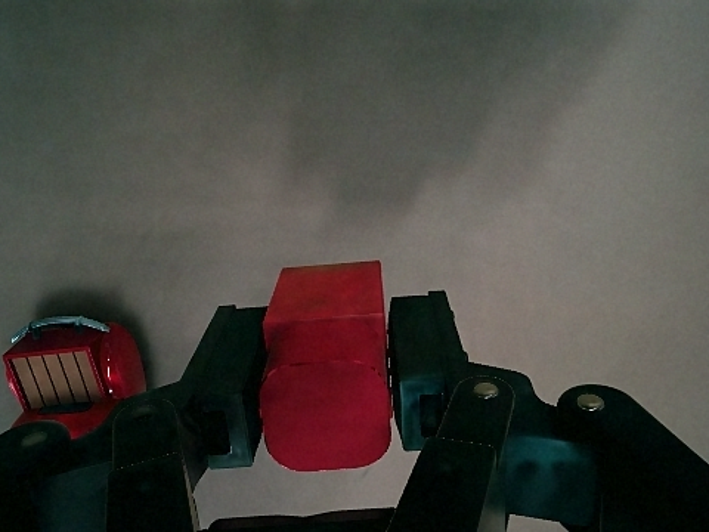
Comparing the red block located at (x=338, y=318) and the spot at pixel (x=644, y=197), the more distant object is the spot at pixel (x=644, y=197).
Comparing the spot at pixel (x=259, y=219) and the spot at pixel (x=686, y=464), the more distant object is the spot at pixel (x=259, y=219).
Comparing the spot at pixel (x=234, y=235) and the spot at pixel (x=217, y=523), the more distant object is the spot at pixel (x=234, y=235).
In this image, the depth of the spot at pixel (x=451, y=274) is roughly 24 cm.
